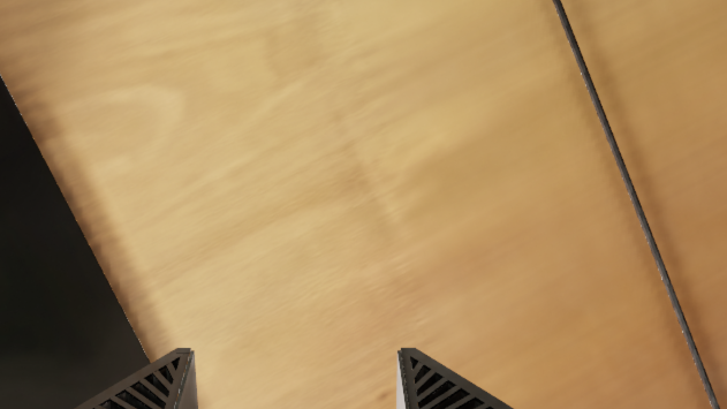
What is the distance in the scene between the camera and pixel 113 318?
364 millimetres

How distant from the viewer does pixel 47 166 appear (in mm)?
354

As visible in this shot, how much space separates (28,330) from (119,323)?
33mm

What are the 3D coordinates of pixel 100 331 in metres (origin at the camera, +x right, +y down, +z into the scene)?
(-0.098, 0.047, 0.363)

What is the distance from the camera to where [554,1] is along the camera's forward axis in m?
0.401

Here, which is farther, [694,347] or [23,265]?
[694,347]

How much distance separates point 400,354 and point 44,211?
0.220 metres

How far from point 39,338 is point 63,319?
0.036 ft

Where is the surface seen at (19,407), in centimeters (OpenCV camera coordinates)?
(-12.7, 7.5, 35.5)

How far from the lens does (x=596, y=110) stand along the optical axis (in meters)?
0.411

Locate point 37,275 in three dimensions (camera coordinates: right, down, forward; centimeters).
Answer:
(-11.9, 2.6, 35.5)

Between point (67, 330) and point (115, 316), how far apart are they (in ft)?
0.059

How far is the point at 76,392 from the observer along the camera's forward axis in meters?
0.361

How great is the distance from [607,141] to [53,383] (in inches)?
9.56

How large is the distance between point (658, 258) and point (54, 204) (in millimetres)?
250

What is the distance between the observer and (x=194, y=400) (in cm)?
17.3

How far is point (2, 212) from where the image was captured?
35.0cm

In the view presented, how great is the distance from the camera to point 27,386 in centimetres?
35.6

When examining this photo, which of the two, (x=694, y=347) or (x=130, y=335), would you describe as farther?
(x=694, y=347)

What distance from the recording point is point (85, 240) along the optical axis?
35.9 cm
